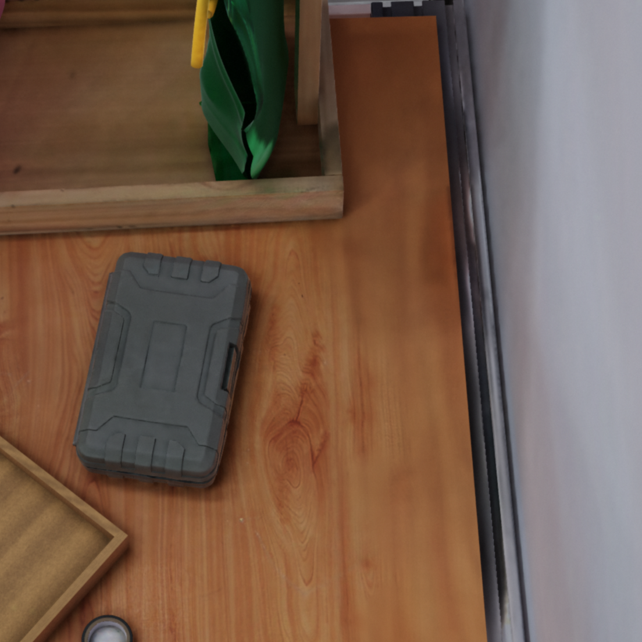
Operator: Please estimate how far the grey tool case at column 177, row 424 lies from the spot at pixel column 494, row 414. Reply in plain English.
Robot: Straight-line distance, the grey tool case at column 177, row 424 to the spot at pixel column 494, row 414: 0.29 metres.
Operator: What's the depth to the grey tool case at column 177, row 424? Answer in a sentence.
Robot: From the lens, the grey tool case at column 177, row 424 is about 1.91 metres away.
Operator: Is the spot at pixel column 494, row 414 nearer to the camera than the yellow rod at column 209, row 3, or the other way round? Answer in a sentence.
Robot: Comparing how far the yellow rod at column 209, row 3 and the spot at pixel column 494, row 414 are from the camera, the nearer is the yellow rod at column 209, row 3.
Operator: quick check: the spot at pixel column 264, row 165 or the spot at pixel column 558, row 600 closer to cam? Answer in a sentence.
Robot: Between the spot at pixel column 264, row 165 and the spot at pixel column 558, row 600, the one that comes first in depth is the spot at pixel column 558, row 600.
